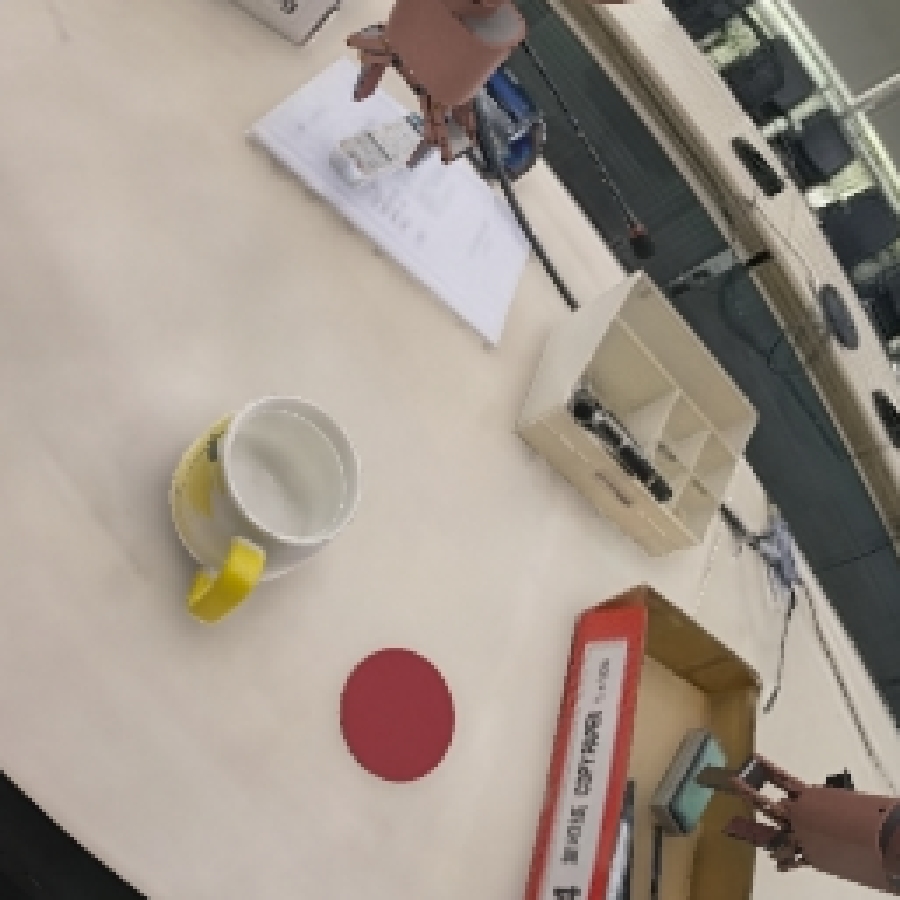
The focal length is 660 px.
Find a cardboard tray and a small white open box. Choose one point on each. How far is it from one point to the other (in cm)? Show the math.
Cardboard tray: at (653, 663), depth ≈ 60.7 cm
Small white open box: at (632, 344), depth ≈ 61.4 cm
Offset in the image plane ≈ 30.7 cm
Depth offset = 61.4 - 60.7 = 0.7 cm
Distance = sqrt(offset in the image plane^2 + depth offset^2) = sqrt(30.7^2 + 0.7^2) = 30.7 cm
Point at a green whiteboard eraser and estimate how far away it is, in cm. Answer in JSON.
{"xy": [684, 810], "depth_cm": 51.1}
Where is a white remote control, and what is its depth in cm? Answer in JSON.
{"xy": [362, 152], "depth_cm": 54.2}
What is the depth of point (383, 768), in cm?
37.7
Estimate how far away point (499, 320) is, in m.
0.631
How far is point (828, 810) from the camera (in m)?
0.378
